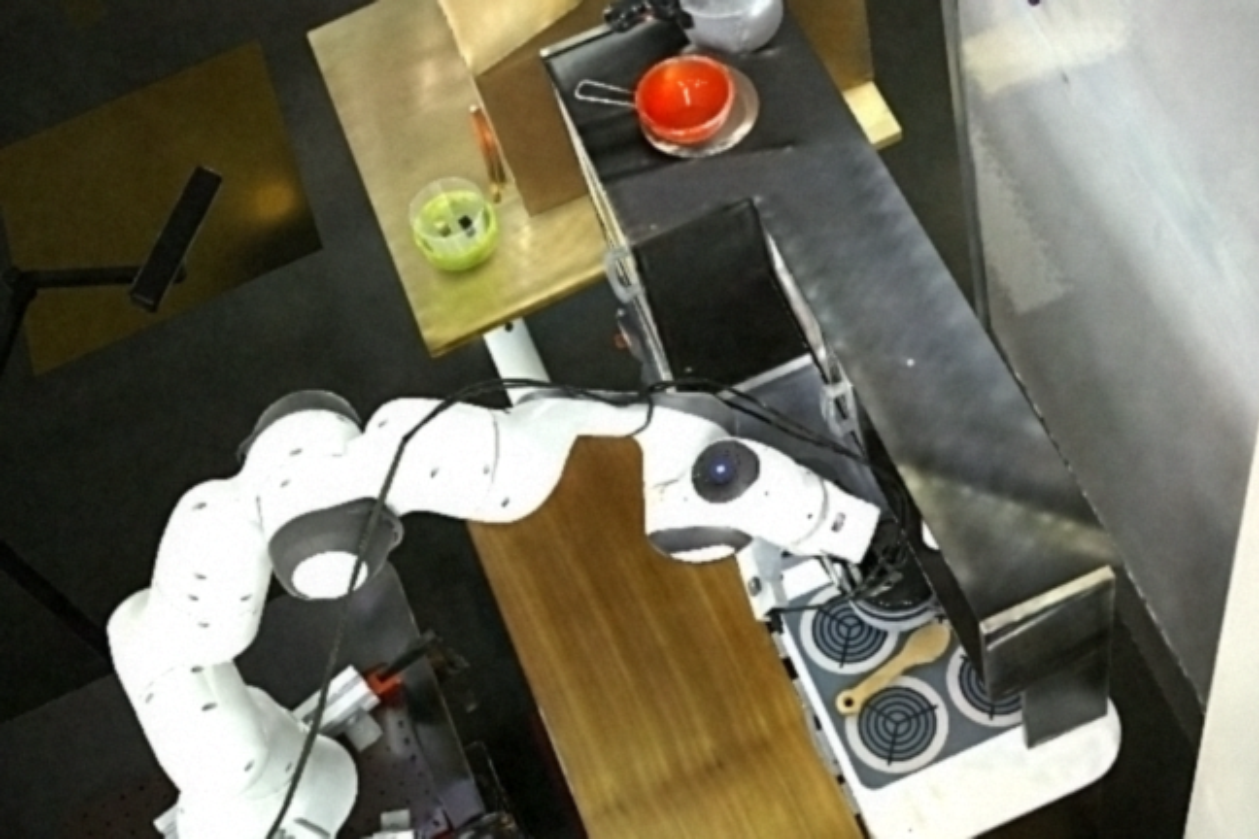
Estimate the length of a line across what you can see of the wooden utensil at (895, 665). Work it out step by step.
Physical span ~ 15.9 cm
Endpoints: (837, 706), (947, 629)
Apparent span = sqrt((947 - 837)**2 + (706 - 629)**2) = 134 px
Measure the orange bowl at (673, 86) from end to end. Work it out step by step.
Physical span ~ 11.2 cm
Endpoints: (635, 98), (733, 98)
Apparent span = 733 - 635 = 98 px
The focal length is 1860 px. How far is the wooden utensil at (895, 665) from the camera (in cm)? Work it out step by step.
Distance from the camera = focal length * physical span / apparent span = 1860 * 15.9 / 134 = 220.7 cm
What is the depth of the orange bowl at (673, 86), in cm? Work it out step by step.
Distance from the camera = focal length * physical span / apparent span = 1860 * 11.2 / 98 = 212.6 cm
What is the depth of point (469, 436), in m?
1.761
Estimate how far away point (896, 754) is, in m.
2.112
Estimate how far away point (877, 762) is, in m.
2.111
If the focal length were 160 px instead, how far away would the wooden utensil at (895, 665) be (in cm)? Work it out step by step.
Distance from the camera = focal length * physical span / apparent span = 160 * 15.9 / 134 = 19.0 cm
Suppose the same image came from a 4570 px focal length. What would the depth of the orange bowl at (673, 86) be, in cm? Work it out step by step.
Distance from the camera = focal length * physical span / apparent span = 4570 * 11.2 / 98 = 522.3 cm
